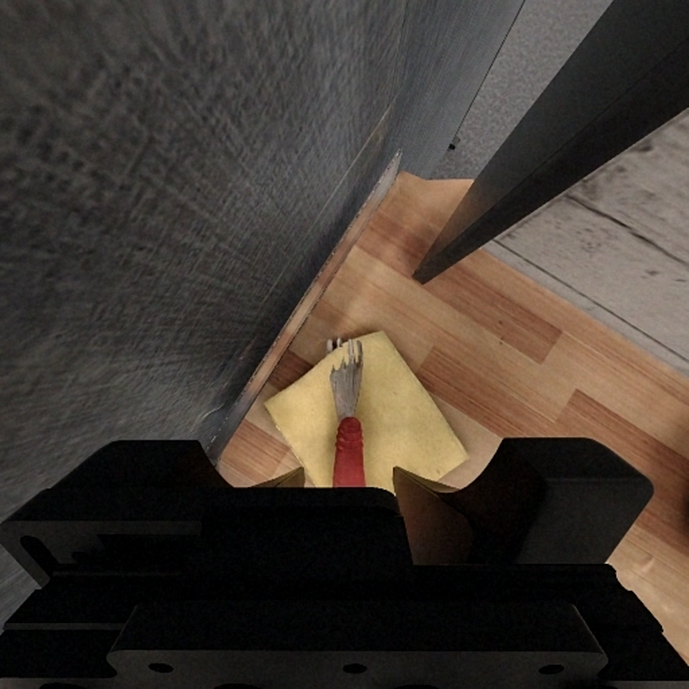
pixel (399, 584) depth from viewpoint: 3 cm.
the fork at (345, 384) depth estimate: 17 cm.
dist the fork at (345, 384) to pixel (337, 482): 6 cm.
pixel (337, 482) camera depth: 16 cm.
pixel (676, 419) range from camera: 17 cm.
